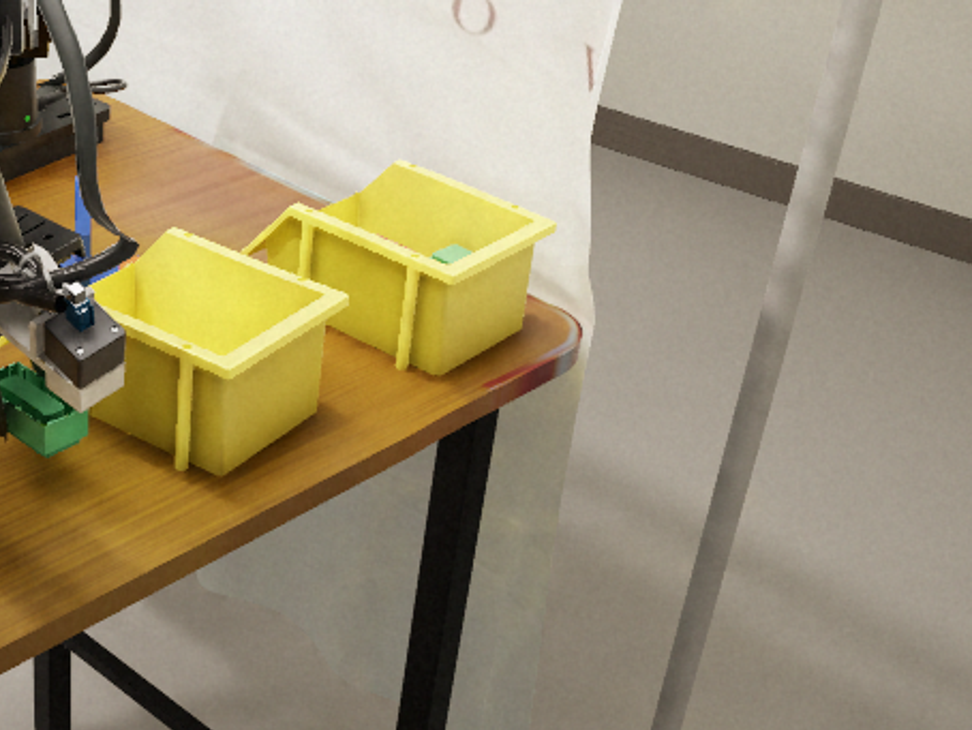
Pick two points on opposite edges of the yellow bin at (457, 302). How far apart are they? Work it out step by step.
True size ≈ 17.7 cm
Edges: (280, 214), (524, 314)
Apparent size = √((524 - 280)² + (314 - 214)²) = 264 px
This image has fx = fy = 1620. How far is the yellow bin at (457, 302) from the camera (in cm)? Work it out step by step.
Depth = focal length × true size / apparent size = 1620 × 17.7 / 264 = 108.6 cm
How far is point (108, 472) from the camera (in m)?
0.92
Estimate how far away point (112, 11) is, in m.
1.27
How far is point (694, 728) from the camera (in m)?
1.88
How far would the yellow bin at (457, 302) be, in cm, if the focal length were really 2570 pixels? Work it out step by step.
Depth = focal length × true size / apparent size = 2570 × 17.7 / 264 = 172.3 cm
